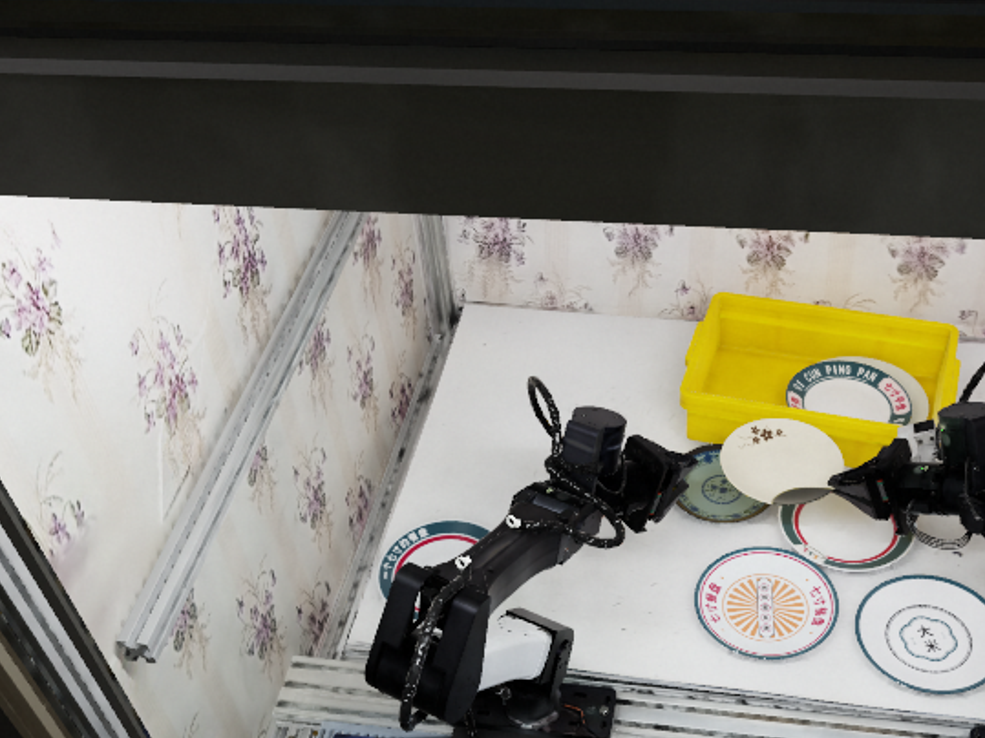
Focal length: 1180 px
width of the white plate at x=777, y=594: 0.6 ft.
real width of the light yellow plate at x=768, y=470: 0.5 ft.
